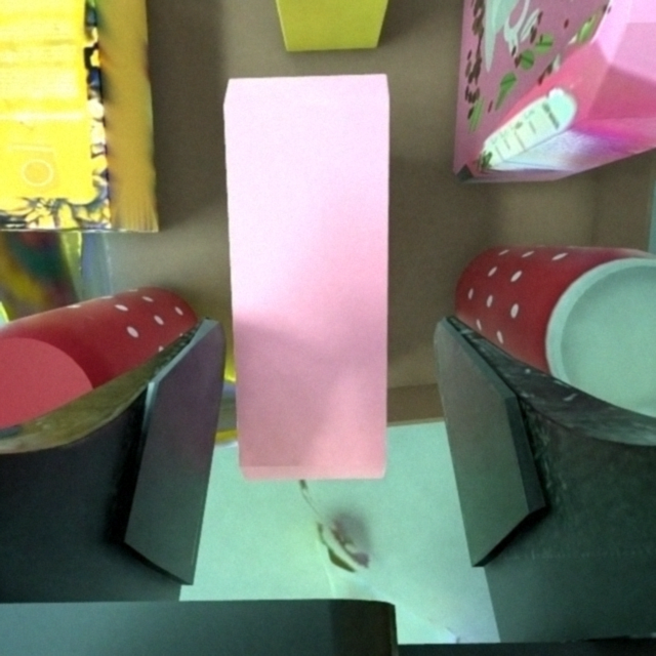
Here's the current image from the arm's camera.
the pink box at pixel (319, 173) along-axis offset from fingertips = 3.2 cm
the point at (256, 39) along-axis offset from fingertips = 19.4 cm
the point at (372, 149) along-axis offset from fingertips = 3.6 cm
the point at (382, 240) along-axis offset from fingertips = 1.8 cm
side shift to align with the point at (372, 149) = right by 1.3 cm
